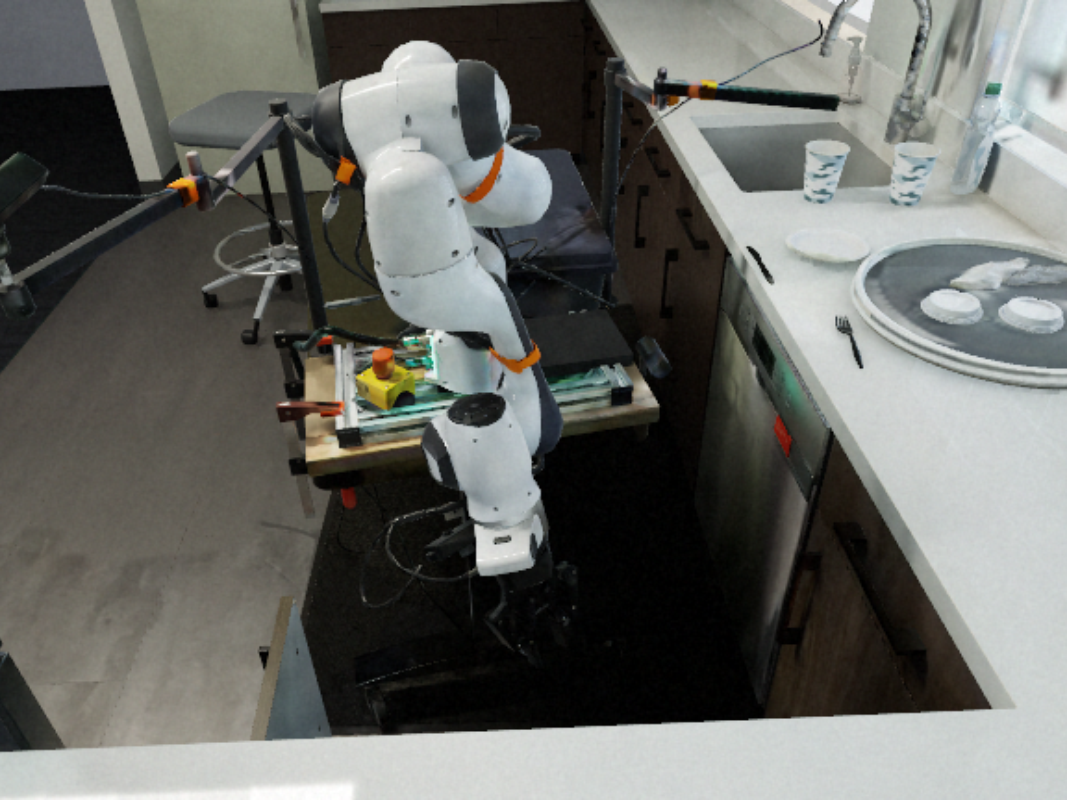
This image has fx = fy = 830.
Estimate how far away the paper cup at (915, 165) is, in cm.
171.2
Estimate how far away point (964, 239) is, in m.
1.535
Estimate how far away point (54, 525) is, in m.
2.312
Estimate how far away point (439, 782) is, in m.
0.754
